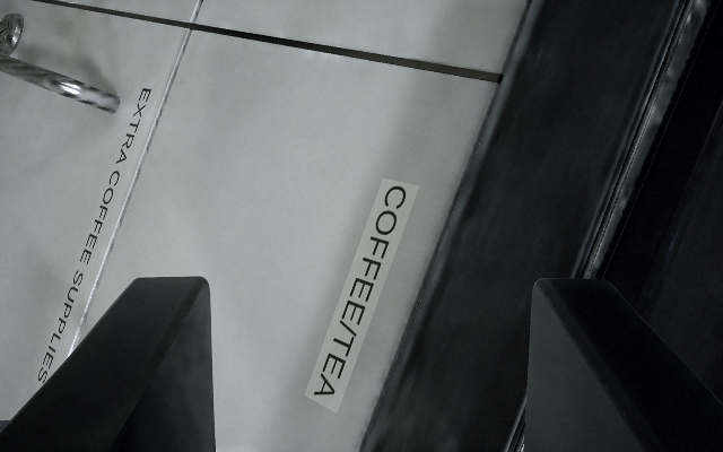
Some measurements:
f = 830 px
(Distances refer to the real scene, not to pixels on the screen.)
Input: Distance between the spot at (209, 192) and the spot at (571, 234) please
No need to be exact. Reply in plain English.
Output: The Euclidean distance from the spot at (209, 192) to the spot at (571, 234) measures 15 cm.
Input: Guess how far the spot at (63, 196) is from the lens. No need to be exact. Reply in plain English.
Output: The spot at (63, 196) has a depth from the camera of 37 cm.
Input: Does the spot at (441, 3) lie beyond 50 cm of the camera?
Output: No
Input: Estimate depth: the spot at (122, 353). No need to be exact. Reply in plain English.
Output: From the lens, the spot at (122, 353) is about 6 cm away.
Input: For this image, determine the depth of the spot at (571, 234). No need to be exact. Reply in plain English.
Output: The spot at (571, 234) lies at roughly 17 cm from the camera.
